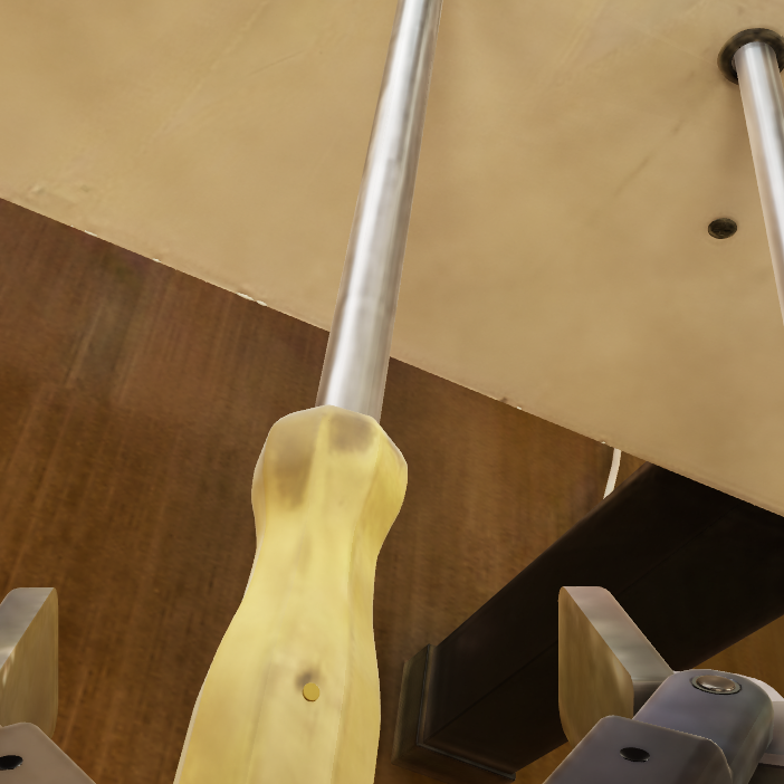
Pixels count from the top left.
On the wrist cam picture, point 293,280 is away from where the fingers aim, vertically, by 3.5 centimetres up.
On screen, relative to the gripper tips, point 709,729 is lower.
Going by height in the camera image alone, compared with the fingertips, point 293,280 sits higher.
